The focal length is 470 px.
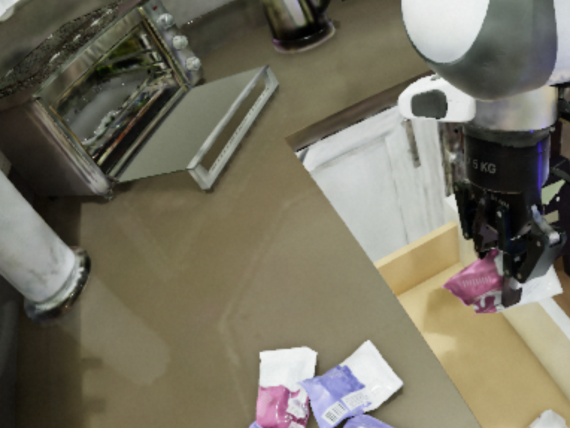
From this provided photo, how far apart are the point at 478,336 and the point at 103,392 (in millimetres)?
558

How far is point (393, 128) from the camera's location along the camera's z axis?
0.95 meters

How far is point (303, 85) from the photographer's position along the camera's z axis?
1.00 m

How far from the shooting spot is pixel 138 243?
806mm

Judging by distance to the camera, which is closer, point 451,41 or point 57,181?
point 451,41

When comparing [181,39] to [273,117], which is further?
[181,39]

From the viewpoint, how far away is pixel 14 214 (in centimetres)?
66.5

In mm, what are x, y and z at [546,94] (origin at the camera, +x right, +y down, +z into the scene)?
(191, -93, 304)

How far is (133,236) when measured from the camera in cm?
82.7

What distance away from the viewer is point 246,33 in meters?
1.35

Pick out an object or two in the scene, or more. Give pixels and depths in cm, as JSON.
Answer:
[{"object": "white paper towel roll", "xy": [36, 254], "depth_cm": 70.4}]

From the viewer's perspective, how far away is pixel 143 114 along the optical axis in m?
1.07

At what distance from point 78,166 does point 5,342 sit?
362 millimetres

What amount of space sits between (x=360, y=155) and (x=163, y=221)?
1.397 feet

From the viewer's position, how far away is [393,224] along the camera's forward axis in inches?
44.52

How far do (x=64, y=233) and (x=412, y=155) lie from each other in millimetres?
759

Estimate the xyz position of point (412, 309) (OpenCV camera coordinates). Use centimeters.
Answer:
(20.4, 15.1, 72.3)

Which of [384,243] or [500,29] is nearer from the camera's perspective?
[500,29]
